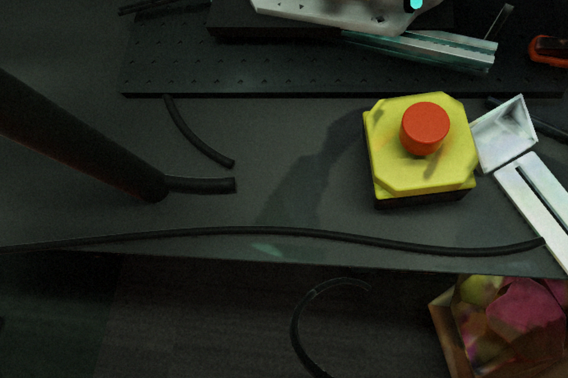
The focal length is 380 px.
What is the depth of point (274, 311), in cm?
99.3
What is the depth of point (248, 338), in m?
0.976
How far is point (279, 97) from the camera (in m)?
0.389
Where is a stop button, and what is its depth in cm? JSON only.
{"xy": [401, 149], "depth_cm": 28.9}
